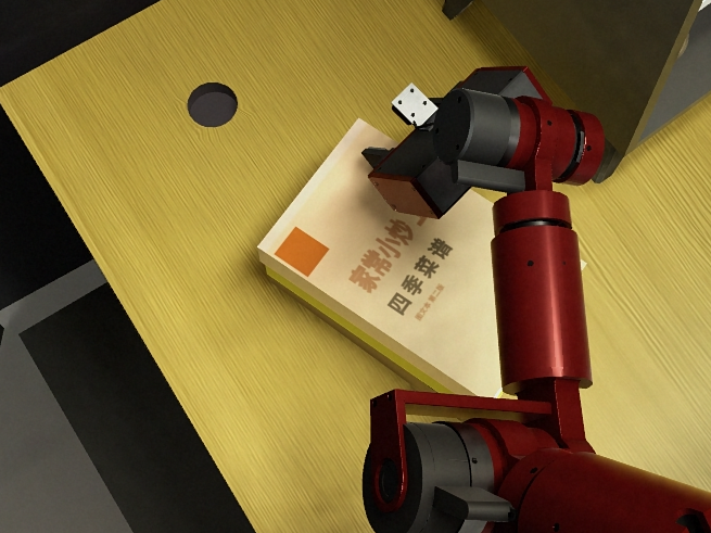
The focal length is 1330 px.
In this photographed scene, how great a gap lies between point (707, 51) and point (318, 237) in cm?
43.1

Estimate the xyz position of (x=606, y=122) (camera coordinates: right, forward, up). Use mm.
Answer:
(242, 1287, 140)

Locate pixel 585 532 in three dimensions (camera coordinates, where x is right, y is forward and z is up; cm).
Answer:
(12.8, 73.8, -14.8)

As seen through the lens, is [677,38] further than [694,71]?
No

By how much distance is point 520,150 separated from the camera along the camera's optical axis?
0.970 metres

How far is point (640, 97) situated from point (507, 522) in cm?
52.2

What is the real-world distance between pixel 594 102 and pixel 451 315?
25.1 centimetres

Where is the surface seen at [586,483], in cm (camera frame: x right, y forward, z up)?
(13.2, 76.2, -12.4)

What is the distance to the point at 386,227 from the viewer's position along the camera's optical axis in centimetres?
127.5

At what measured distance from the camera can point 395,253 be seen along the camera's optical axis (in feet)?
4.152

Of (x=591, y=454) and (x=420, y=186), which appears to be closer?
(x=591, y=454)

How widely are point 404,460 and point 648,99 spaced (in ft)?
1.624

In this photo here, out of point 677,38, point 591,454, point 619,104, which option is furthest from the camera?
point 619,104

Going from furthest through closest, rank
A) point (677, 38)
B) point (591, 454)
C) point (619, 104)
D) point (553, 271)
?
point (619, 104) > point (677, 38) > point (553, 271) > point (591, 454)

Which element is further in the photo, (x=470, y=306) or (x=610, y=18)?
(x=470, y=306)

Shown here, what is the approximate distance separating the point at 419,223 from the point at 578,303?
1.170 feet

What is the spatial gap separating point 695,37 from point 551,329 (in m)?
0.531

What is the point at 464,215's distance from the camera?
1279 millimetres

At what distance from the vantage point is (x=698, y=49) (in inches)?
52.20

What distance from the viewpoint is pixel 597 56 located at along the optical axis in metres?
1.221

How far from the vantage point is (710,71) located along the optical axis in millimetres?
1317

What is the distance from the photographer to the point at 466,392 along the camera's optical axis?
4.042ft

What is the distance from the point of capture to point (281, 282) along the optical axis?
133.6 centimetres
